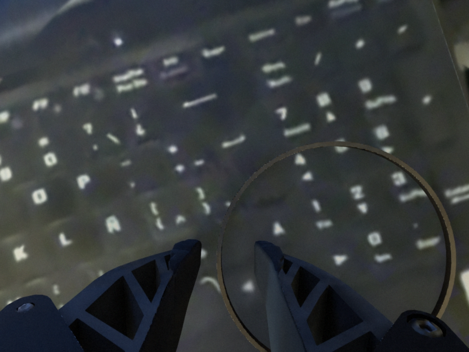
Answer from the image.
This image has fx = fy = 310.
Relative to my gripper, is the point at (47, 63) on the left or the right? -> Left!
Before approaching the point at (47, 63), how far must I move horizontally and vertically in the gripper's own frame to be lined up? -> Left by 6.9 cm, up by 7.2 cm.
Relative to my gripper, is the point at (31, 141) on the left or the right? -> Left!
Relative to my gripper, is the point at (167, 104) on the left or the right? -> Left!
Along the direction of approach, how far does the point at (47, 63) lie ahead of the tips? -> 1.7 cm.
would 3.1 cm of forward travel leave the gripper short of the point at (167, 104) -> no
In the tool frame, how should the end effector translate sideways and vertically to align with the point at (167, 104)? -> Left by 2.3 cm, up by 5.7 cm.
